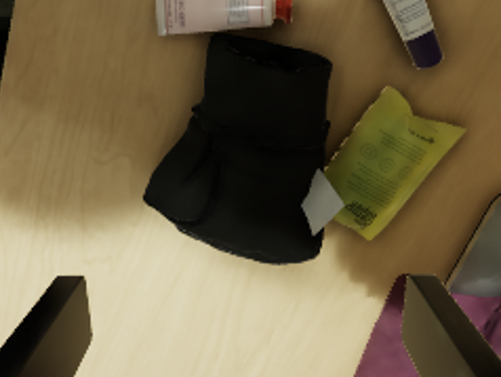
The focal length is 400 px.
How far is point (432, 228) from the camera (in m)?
0.290
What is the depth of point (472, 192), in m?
0.280
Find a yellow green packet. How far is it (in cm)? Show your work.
Location: (396, 152)
Edge pixels: (349, 133), (416, 187)
Apparent span = √((416 - 349)² + (187 - 133)²) = 86 px
Physical span ≈ 5.9 cm
Depth = focal length · physical span / apparent span = 400 · 5.9 / 86 = 27.4 cm
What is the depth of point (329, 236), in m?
0.292
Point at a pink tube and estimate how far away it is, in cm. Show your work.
Location: (253, 7)
Edge pixels: (156, 9), (275, 9)
Apparent span = 275 - 156 = 119 px
Physical span ≈ 7.2 cm
Depth = focal length · physical span / apparent span = 400 · 7.2 / 119 = 24.2 cm
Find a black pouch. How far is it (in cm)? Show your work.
Location: (230, 154)
Edge pixels: (221, 252), (308, 50)
Apparent span = √((308 - 221)² + (252 - 50)²) = 220 px
Physical span ≈ 13.5 cm
Depth = focal length · physical span / apparent span = 400 · 13.5 / 220 = 24.5 cm
